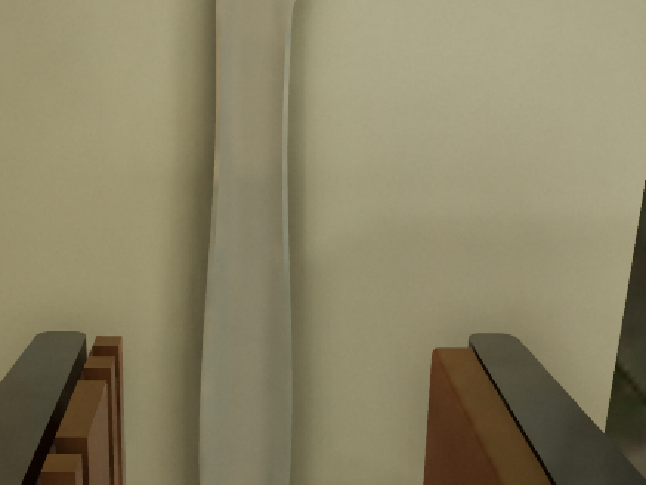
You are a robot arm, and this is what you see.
How far must I push the gripper forward so the fingertips line up with the beige knife @ (259, 394)? Answer in centimeters.
approximately 2.9 centimetres
How close are the fingertips to the spot at pixel (247, 55), distance-wise? Answer in centimeters.
approximately 4.4 centimetres
What's the forward offset of the spot at pixel (228, 219) from the fingertips along the tool axis? Answer in centimeters.
approximately 3.2 centimetres
Work out how the tool tip must move in its own frame to touch the spot at pixel (266, 262). Answer in centimeters.
0.0 centimetres left, 0.4 centimetres up, 3.1 centimetres forward
